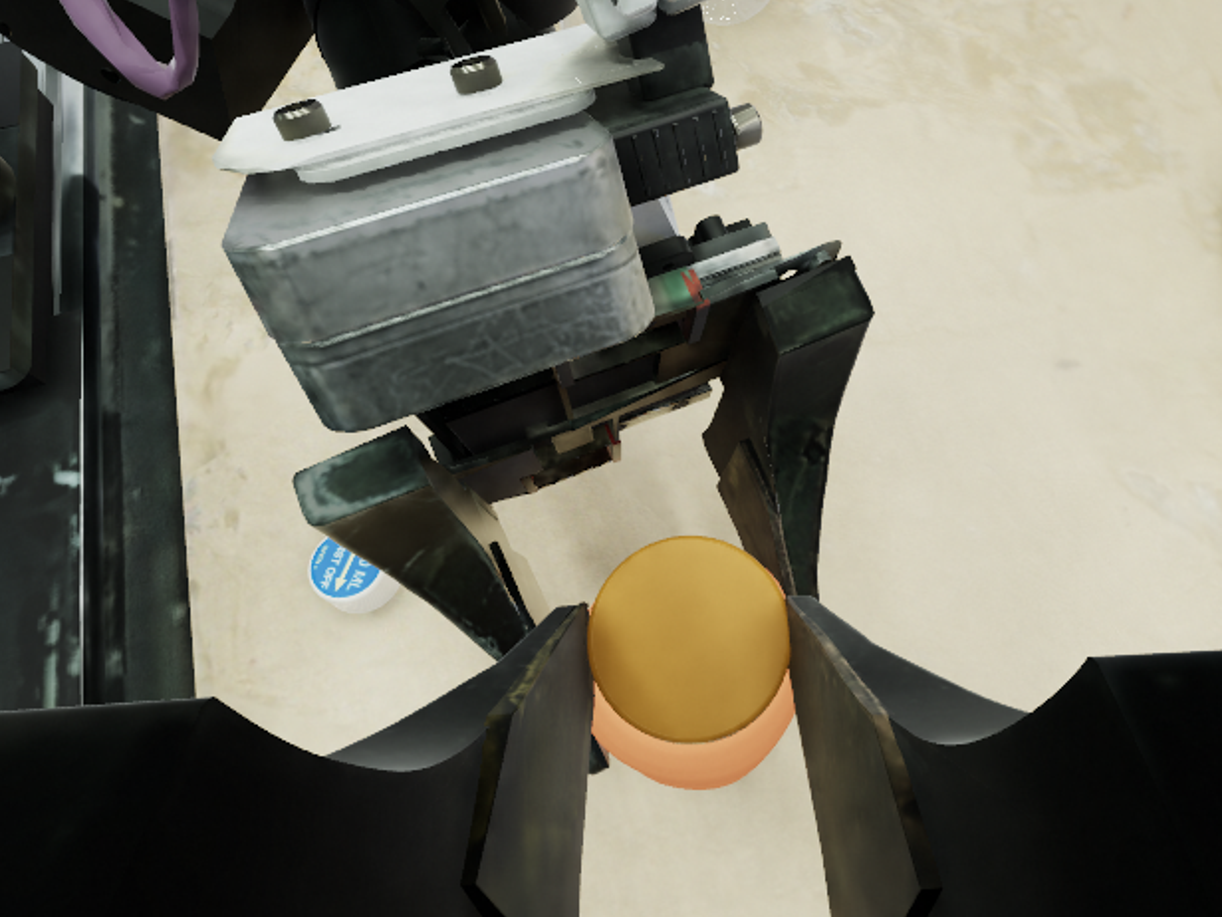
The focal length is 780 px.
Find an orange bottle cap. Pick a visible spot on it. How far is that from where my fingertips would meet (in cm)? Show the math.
Where the fingertips would meet: at (687, 592), depth ≈ 14.9 cm
Orange bottle cap: at (697, 644), depth ≈ 14.8 cm
Forward = object depth − fingertip depth = 14.8 − 14.9 = -0.1 cm
Right of the fingertips ≈ 0.2 cm
Down from the fingertips ≈ 1.0 cm
Straight-line distance = √(forward² + right² + down²) = √((-0.1)² + 0.2² + 1.0²) = 1.0 cm
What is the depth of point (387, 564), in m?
0.151
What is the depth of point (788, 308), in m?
0.146
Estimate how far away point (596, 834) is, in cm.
26.4
